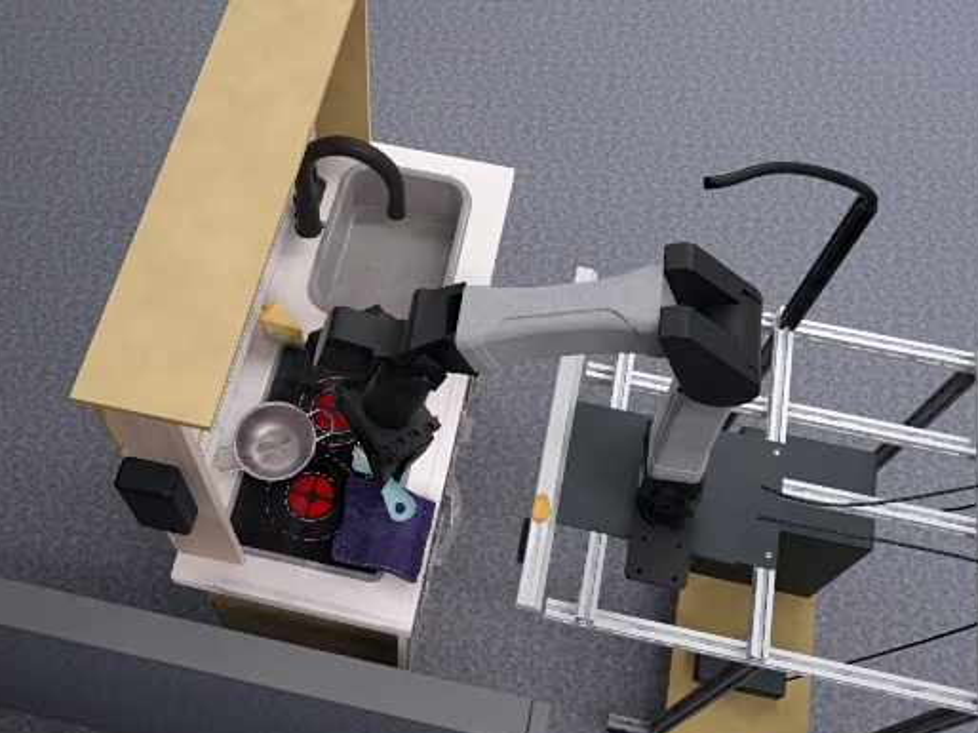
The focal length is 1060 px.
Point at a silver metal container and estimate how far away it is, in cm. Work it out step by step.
Position in the image: (273, 444)
Opposite edges: (268, 479), (280, 401)
Apparent size = sqrt((280 - 268)^2 + (479 - 401)^2) = 79 px
Actual size ≈ 9.4 cm
Distance from the camera = focal length * actual size / apparent size = 1060 * 9.4 / 79 = 126.1 cm
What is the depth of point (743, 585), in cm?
177.5
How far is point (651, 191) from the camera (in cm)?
222.9
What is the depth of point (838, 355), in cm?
206.7
